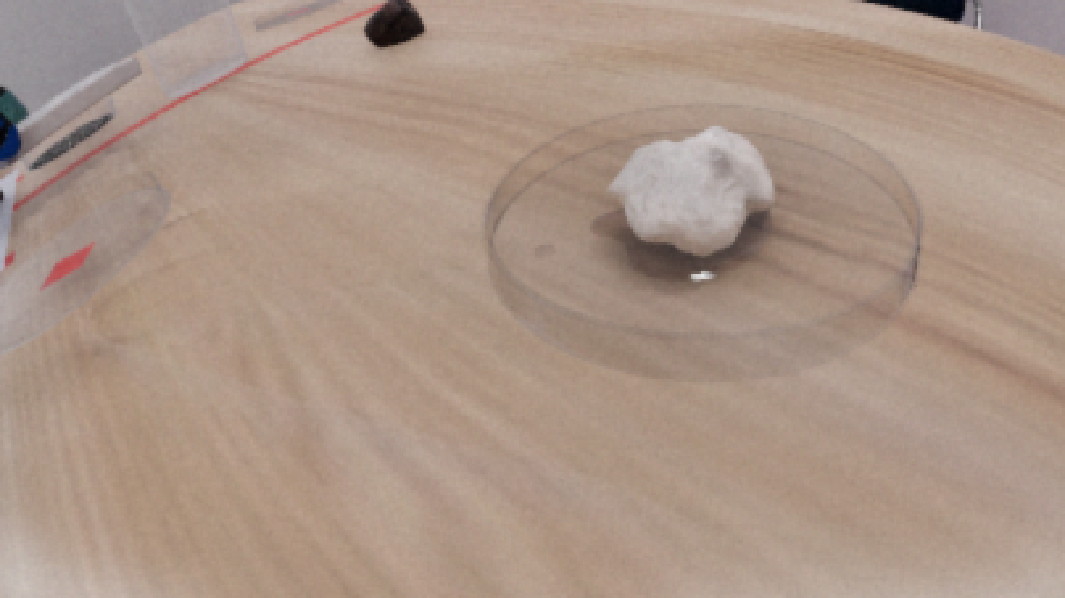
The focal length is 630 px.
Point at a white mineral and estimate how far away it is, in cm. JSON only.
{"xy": [713, 185], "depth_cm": 10.9}
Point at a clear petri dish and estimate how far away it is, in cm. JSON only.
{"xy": [594, 285], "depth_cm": 11.7}
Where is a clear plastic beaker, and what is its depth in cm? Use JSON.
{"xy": [193, 38], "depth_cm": 32.0}
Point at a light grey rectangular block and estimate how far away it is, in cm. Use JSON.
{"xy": [32, 130], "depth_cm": 23.3}
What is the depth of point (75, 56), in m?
1.115
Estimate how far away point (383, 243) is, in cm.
14.6
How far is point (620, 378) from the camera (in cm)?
10.3
